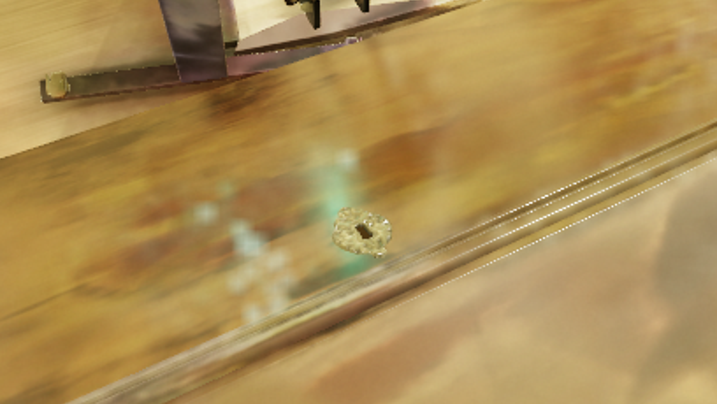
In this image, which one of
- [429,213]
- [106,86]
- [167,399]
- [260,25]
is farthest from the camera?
[260,25]

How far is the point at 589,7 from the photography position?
569 mm

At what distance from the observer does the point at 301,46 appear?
4.993 ft

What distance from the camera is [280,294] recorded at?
12.49 inches

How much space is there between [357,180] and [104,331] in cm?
16.0

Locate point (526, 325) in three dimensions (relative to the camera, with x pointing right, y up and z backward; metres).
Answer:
(0.081, -0.060, -0.314)

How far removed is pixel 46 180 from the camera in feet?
1.60

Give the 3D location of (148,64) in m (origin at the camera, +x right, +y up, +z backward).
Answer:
(-0.468, 0.309, -1.462)

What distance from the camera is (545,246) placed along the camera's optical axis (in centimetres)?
32.7

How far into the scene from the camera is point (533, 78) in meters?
0.47

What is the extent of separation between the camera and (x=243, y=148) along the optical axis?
1.526 ft

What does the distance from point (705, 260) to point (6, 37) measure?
4.943 feet

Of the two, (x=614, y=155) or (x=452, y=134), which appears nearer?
(x=614, y=155)

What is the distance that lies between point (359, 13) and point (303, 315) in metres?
1.31

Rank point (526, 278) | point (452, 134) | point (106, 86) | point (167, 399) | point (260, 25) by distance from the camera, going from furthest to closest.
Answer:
1. point (260, 25)
2. point (106, 86)
3. point (452, 134)
4. point (526, 278)
5. point (167, 399)

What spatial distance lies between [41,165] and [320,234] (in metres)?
0.28

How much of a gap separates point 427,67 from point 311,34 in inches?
39.84

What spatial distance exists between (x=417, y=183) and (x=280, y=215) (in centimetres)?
8.1

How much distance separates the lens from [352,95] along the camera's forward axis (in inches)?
19.95

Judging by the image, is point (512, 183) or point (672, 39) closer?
point (512, 183)

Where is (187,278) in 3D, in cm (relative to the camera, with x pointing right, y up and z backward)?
(-8.9, -3.9, -34.5)

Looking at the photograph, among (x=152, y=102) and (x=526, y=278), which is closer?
(x=526, y=278)

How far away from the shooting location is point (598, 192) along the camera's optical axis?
1.121 ft
